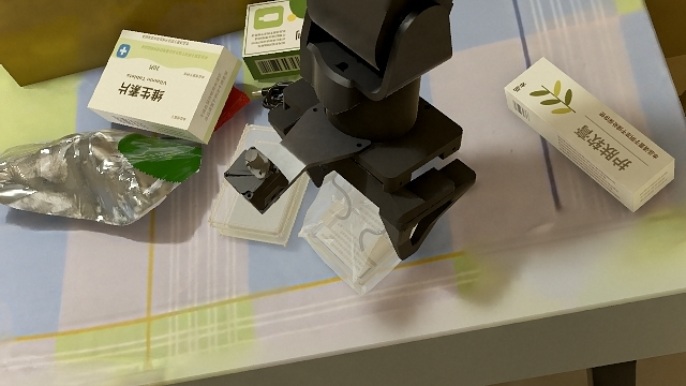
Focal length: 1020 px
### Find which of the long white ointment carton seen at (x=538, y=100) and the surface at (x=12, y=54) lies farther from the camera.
surface at (x=12, y=54)

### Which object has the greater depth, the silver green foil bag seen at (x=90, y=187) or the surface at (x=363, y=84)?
silver green foil bag seen at (x=90, y=187)

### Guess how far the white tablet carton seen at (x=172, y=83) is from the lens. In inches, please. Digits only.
30.4

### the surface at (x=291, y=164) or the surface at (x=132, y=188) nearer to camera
surface at (x=291, y=164)

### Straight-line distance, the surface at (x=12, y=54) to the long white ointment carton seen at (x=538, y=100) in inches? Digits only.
17.0

